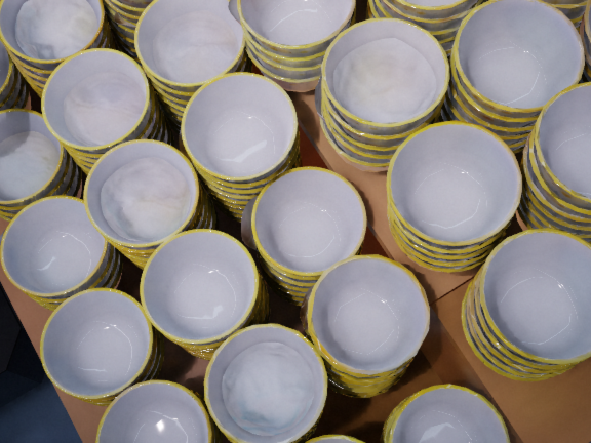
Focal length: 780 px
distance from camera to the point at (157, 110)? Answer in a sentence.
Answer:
The distance from the camera to the point at (157, 110) is 905 millimeters.
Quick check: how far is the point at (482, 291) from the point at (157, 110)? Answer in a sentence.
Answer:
From the point at (482, 291) to the point at (157, 110) it is 444 millimeters.
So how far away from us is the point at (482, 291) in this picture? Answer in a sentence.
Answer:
From where the picture was taken, the point at (482, 291) is about 656 millimeters away.
